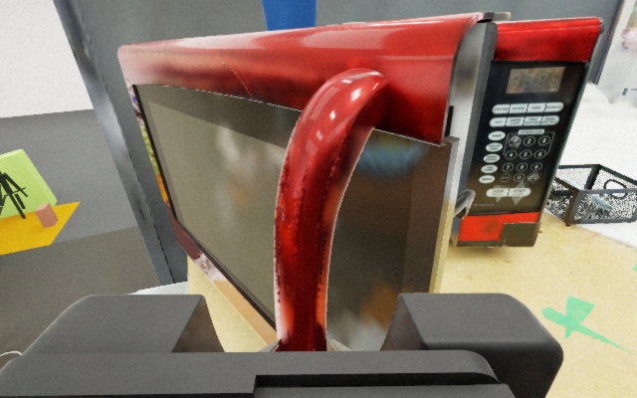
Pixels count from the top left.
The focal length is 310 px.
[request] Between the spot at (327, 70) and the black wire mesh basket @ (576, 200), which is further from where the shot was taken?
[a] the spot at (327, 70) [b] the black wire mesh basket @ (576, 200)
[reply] b
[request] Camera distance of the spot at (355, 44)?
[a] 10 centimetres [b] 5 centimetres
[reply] a
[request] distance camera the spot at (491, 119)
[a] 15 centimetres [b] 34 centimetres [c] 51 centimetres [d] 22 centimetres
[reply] b
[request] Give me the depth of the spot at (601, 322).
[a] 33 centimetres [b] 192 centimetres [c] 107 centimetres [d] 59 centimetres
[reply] a
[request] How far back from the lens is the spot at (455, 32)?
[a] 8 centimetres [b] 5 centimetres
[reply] a
